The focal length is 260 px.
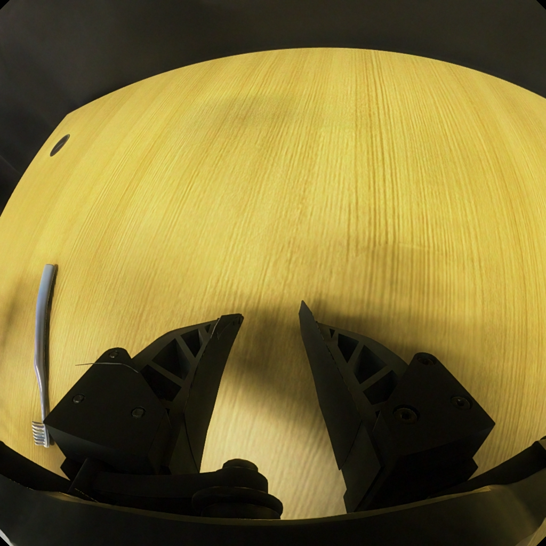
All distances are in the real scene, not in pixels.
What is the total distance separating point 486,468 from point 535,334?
9.3 cm

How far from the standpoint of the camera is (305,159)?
194 millimetres

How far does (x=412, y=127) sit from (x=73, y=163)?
452mm

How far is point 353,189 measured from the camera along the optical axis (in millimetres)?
175

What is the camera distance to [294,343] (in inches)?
5.73

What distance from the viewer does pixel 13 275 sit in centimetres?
24.5

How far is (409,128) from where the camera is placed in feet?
0.62

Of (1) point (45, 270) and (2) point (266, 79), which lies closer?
(1) point (45, 270)

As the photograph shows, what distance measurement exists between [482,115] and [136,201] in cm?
37.3

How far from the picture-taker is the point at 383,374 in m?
0.07

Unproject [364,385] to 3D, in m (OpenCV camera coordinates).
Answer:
(0.024, 0.030, 0.062)

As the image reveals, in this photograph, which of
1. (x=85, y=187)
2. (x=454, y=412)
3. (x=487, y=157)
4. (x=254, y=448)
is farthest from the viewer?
(x=85, y=187)

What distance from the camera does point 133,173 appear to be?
0.24 meters

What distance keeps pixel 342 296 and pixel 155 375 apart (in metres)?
0.11

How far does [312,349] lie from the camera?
10.0 cm

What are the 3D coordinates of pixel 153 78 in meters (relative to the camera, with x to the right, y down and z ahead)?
(-0.223, -0.364, 0.357)

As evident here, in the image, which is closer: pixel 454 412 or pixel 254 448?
pixel 454 412
